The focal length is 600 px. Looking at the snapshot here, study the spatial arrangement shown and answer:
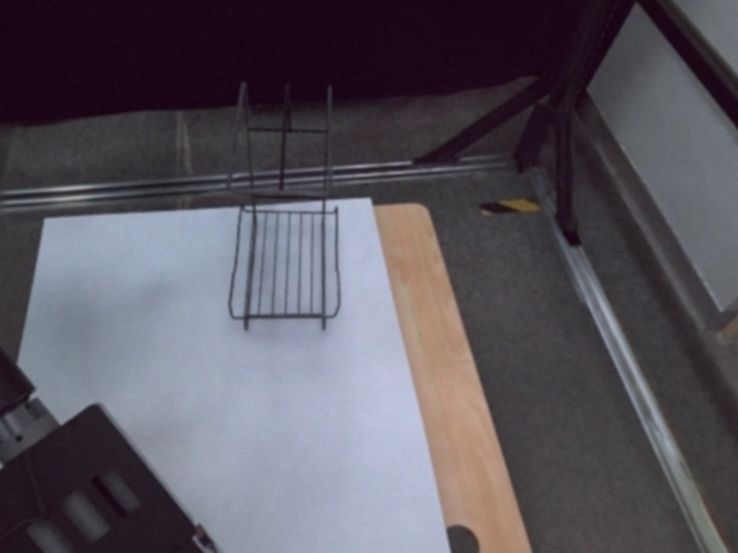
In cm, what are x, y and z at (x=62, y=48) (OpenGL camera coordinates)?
(-88.0, 65.7, -174.7)

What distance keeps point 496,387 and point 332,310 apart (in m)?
0.771

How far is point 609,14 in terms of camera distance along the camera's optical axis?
1509 mm

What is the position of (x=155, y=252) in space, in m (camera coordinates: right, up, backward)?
(-0.315, 0.036, -0.893)

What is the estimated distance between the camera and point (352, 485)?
2.343ft

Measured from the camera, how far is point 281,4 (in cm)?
177.5

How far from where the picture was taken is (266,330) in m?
0.830

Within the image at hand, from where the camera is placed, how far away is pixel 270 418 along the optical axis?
75.6 centimetres

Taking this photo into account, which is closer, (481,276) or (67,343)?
(67,343)

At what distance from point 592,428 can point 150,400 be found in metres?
1.095

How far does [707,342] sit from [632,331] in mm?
217

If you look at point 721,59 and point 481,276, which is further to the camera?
point 481,276

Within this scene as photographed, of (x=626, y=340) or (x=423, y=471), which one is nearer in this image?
(x=423, y=471)

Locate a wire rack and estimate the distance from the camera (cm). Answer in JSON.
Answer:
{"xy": [250, 252], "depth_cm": 86.8}

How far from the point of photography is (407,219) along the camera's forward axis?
0.999 m

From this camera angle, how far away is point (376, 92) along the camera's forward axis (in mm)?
2102

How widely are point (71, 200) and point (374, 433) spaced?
4.328 feet

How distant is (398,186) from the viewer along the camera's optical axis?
1880 millimetres
